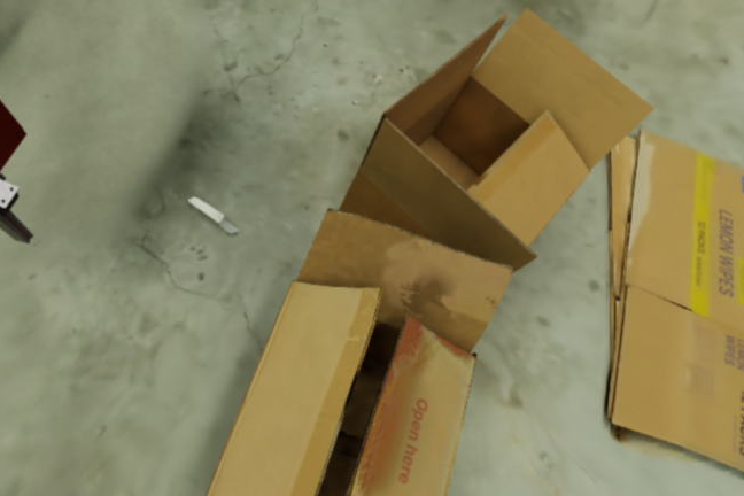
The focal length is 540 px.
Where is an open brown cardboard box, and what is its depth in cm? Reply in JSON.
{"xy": [332, 413], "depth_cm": 66.8}
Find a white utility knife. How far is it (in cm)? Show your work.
Position in the image: (201, 204)
Edge pixels: (190, 198), (237, 231)
Apparent size = √((237 − 190)² + (231 − 198)²) = 57 px
True size ≈ 11.3 cm
Distance from the camera = focal length × true size ÷ apparent size = 540 × 11.3 ÷ 57 = 107.1 cm
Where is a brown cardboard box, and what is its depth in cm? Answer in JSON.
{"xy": [482, 165], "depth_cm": 119.0}
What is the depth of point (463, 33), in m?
1.404
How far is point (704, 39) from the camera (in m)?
1.575
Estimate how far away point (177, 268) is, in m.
1.016
